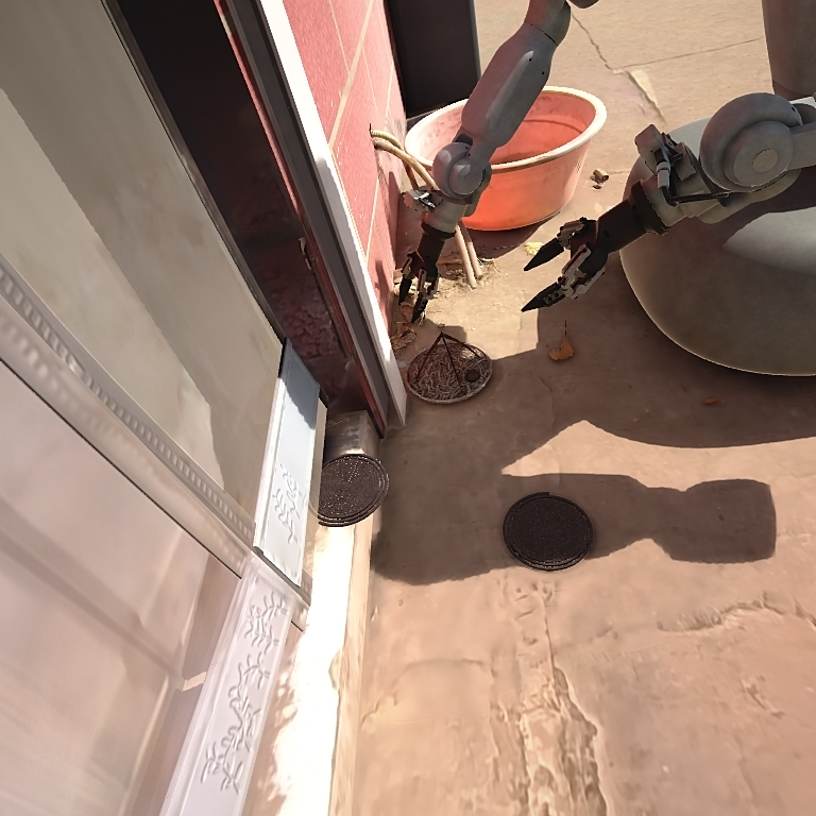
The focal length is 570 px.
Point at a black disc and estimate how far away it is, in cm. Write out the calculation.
Location: (537, 533)
Edges: (504, 517), (590, 547)
Apparent size = √((590 − 504)² + (547 − 517)²) = 91 px
True size ≈ 12.3 cm
Depth = focal length × true size / apparent size = 570 × 12.3 / 91 = 77.0 cm
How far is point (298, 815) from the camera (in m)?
0.56
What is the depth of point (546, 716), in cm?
63.9
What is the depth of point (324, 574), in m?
0.74
